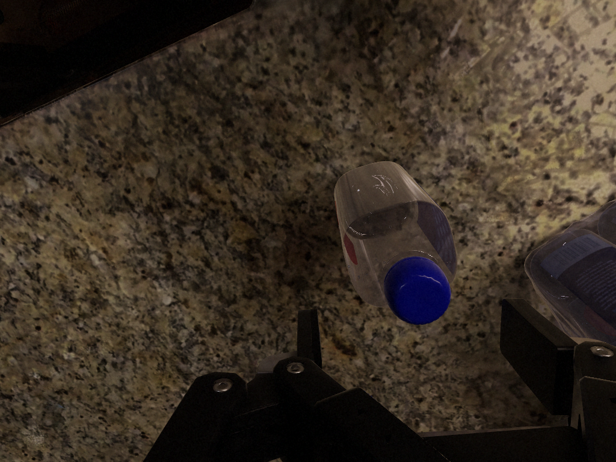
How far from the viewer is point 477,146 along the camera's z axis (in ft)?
1.196

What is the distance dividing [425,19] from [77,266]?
14.32 inches

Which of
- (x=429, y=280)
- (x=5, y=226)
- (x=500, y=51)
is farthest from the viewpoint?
(x=5, y=226)

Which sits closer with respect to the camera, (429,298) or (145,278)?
(429,298)

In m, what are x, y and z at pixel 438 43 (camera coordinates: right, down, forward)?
(0.100, -0.144, 0.338)

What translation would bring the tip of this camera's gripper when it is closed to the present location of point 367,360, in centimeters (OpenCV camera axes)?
(2.2, 9.3, 27.0)

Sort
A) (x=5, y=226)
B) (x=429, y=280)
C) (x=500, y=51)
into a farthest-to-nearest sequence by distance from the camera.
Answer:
(x=5, y=226) → (x=500, y=51) → (x=429, y=280)

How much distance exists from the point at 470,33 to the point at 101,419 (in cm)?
50.6

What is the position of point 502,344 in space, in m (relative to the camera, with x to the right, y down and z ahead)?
(0.071, 0.041, 0.160)

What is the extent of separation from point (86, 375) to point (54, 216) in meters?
0.169

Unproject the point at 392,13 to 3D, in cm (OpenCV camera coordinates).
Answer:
(6.4, -16.3, 33.2)

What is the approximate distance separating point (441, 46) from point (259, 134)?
158mm

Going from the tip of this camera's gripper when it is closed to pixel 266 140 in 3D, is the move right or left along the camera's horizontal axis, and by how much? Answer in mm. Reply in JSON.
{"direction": "left", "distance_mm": 72}

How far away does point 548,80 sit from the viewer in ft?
1.137

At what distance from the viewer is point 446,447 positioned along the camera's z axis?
88 millimetres

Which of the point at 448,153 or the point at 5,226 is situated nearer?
the point at 448,153

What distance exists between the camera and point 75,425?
18.48 inches

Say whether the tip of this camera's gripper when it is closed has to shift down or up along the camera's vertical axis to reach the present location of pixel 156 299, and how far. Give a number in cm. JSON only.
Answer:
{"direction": "down", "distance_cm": 3.0}

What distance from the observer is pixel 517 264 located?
400mm

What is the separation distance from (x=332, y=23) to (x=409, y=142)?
11.0cm

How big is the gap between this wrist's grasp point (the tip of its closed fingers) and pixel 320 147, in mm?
226

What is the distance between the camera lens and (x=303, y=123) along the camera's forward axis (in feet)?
1.181

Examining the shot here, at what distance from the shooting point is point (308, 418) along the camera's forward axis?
9.7cm

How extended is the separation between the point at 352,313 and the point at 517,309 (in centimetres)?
27.8

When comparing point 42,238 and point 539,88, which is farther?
point 42,238

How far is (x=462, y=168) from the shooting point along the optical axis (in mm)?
371

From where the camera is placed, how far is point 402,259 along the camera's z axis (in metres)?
0.224
